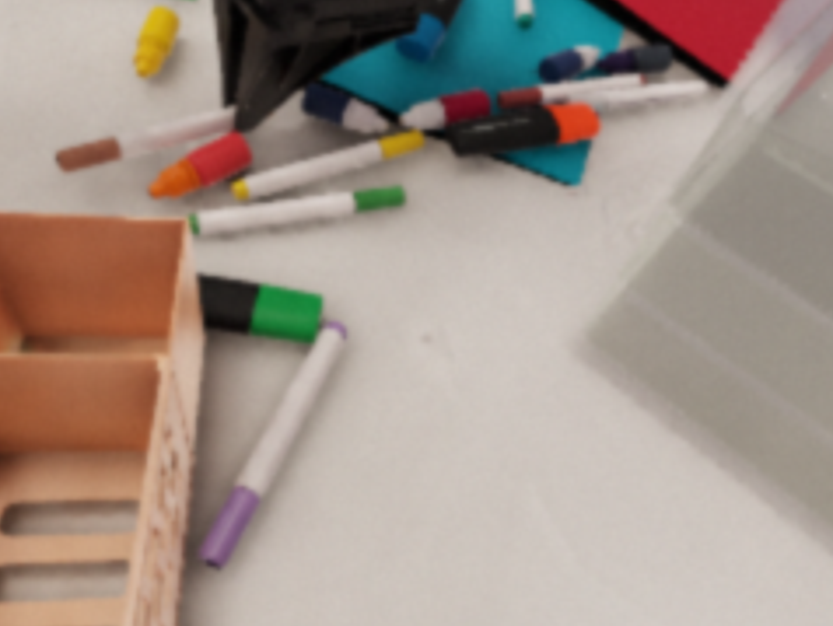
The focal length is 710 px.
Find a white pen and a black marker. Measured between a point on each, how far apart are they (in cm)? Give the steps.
White pen: pixel (302, 169), depth ≈ 41.2 cm
Black marker: pixel (533, 134), depth ≈ 44.9 cm
Difference across the image ≈ 14.4 cm
Depth difference = 44.9 - 41.2 = 3.7 cm
Straight-line distance = √(difference across the image² + depth difference²) = √(14.4² + 3.7²) = 14.9 cm
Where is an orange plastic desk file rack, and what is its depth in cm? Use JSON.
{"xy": [29, 330], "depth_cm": 32.9}
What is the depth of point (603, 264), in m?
0.418
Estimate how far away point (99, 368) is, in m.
0.242
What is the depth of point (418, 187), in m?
0.434
